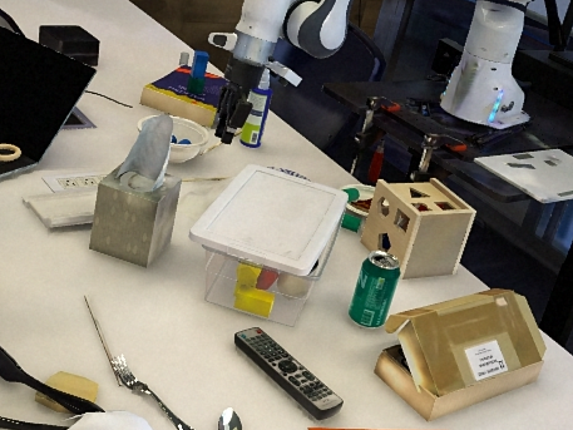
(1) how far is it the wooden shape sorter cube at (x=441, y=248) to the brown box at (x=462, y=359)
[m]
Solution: 0.37 metres
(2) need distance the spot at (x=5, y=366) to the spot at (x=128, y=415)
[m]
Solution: 0.19 metres
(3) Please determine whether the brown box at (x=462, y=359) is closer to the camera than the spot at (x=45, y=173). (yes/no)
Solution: yes
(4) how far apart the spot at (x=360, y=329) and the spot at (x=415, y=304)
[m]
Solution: 0.16 metres
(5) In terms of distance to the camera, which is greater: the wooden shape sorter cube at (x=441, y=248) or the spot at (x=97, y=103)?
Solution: the spot at (x=97, y=103)
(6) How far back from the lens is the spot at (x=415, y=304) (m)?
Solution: 1.68 metres
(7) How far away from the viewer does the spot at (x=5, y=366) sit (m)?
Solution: 1.26 metres
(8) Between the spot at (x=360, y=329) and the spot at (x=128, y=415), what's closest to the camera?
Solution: the spot at (x=128, y=415)
